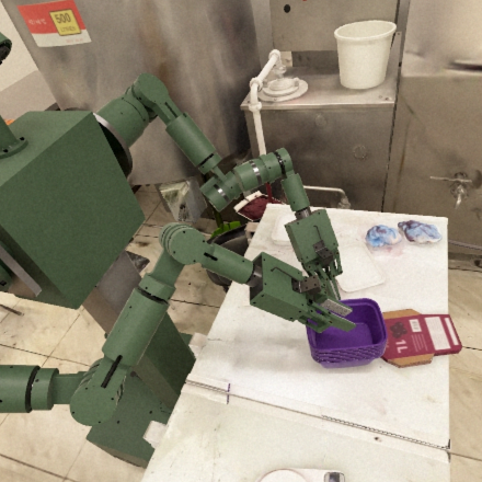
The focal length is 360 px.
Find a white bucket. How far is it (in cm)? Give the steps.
Position in the image: (371, 60)
Opposite edges: (365, 21), (365, 88)
Apparent size = 88 − 21 = 67 px
True size ≈ 27.4 cm
Depth = focal length × true size ÷ apparent size = 360 × 27.4 ÷ 67 = 147.2 cm
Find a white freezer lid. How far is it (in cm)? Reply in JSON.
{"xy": [288, 373], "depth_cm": 87.8}
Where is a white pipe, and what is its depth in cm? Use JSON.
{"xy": [282, 68], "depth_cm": 158.1}
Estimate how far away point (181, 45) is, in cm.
148.0
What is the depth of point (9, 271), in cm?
62.1
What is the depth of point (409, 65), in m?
1.42
